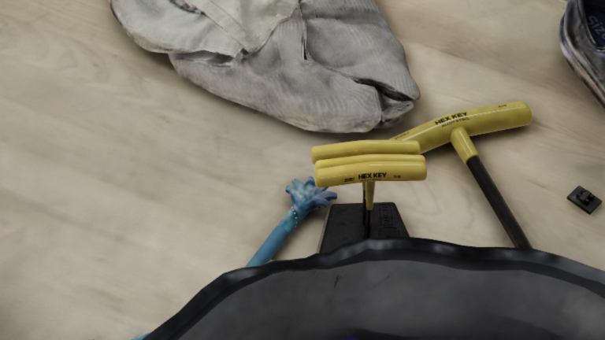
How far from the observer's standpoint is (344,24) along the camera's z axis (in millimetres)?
1314

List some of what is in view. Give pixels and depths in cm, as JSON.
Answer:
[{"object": "small black clip", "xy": [578, 194], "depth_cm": 121.7}, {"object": "long thin blue tube", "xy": [309, 195], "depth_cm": 120.9}, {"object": "yellow handle hex key", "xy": [474, 121], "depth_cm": 125.2}, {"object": "grey cloth", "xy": [354, 82], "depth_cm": 126.6}]

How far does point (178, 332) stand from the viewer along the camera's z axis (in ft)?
2.570

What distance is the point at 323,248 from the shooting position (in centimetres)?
116.4

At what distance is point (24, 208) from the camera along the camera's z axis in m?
1.219

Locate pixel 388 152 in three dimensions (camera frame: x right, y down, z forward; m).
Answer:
(0.063, -0.013, 1.110)

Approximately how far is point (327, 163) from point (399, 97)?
0.654ft

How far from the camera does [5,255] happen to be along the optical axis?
1190mm

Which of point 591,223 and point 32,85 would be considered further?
point 32,85

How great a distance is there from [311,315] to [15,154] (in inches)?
18.18

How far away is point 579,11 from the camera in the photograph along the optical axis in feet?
4.174

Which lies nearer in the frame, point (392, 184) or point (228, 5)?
point (392, 184)

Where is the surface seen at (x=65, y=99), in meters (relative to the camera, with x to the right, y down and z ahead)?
(-0.200, -0.060, 1.293)

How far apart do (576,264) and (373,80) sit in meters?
0.490

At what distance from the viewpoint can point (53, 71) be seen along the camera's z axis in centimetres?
131.4

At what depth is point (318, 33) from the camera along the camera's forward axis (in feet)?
4.269

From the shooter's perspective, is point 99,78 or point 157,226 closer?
point 157,226

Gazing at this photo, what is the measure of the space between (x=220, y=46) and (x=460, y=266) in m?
0.527
